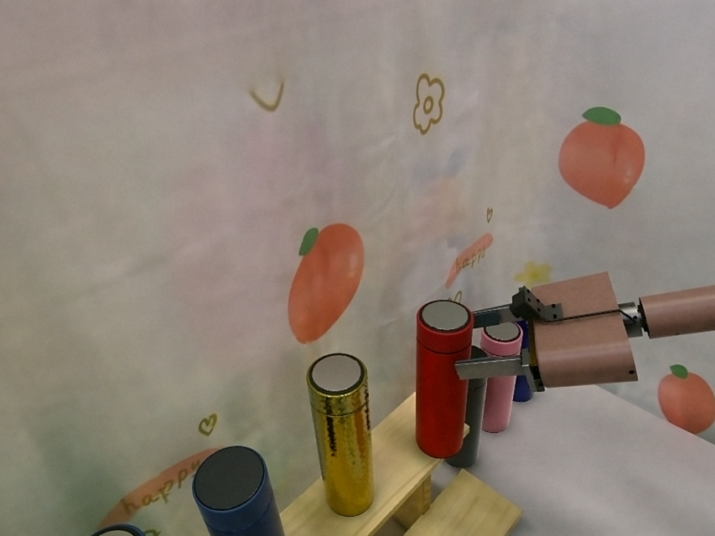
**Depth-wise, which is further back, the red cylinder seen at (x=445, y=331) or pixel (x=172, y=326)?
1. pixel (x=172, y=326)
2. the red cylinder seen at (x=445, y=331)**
2

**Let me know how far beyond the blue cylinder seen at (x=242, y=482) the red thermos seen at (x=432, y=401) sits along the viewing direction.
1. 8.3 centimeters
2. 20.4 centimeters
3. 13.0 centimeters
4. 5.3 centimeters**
2

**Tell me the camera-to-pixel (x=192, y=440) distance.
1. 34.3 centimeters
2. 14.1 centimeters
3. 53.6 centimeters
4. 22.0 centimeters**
3

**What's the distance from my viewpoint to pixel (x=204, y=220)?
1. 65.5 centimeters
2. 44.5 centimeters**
2

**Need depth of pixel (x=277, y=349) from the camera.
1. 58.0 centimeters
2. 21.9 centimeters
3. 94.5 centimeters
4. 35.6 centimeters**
1

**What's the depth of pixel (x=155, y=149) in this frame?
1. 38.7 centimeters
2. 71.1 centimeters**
1

